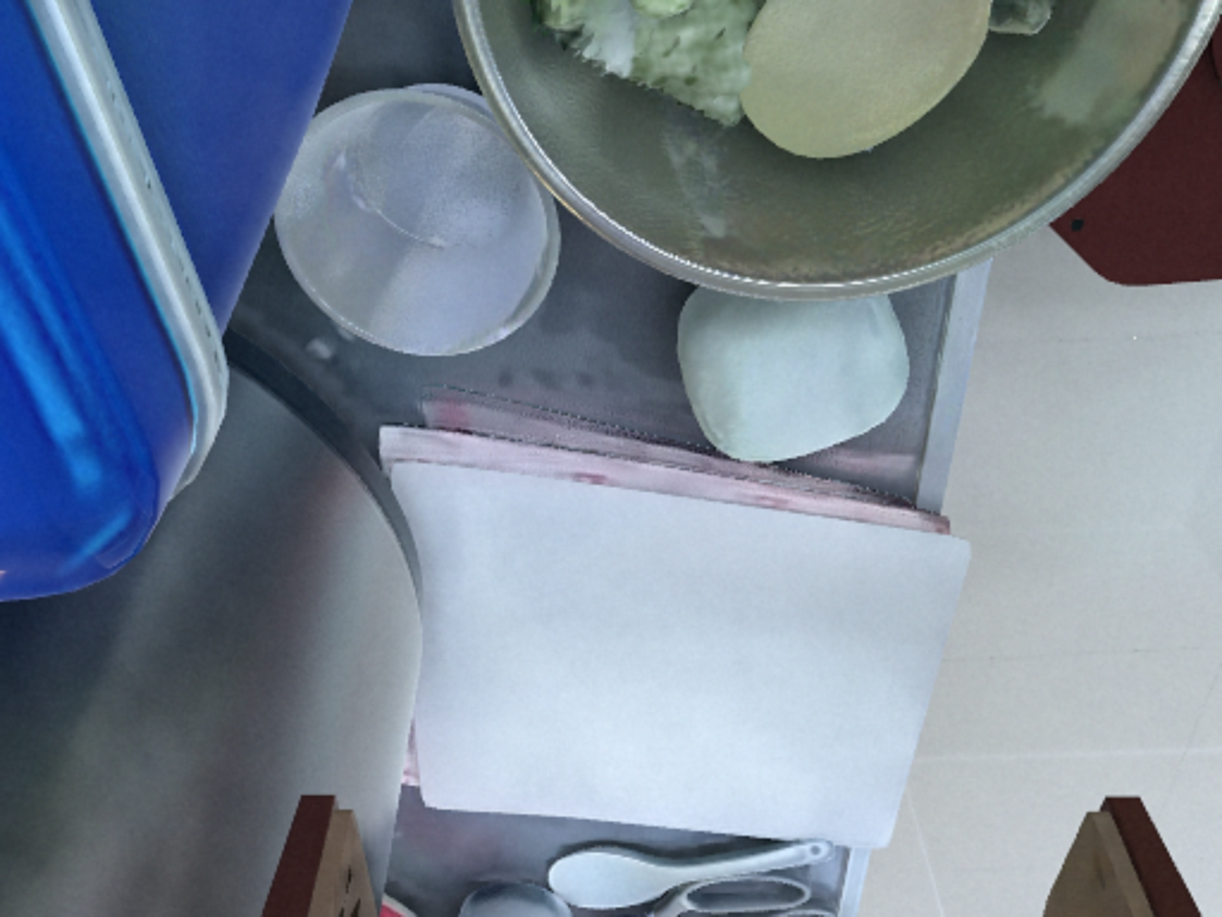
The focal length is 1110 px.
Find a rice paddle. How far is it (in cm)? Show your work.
Pixel: (624, 875)
Opposite edges: (549, 883), (835, 851)
Apparent size = √((835 - 549)² + (883 - 851)²) = 288 px
True size ≈ 18.4 cm
Depth = focal length · true size / apparent size = 1110 · 18.4 / 288 = 70.9 cm
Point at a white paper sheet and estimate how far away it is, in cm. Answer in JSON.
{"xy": [702, 686], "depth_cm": 58.6}
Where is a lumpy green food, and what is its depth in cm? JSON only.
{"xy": [681, 56], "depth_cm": 36.3}
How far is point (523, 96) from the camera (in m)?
0.341
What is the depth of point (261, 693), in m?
0.365
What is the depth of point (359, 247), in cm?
43.1
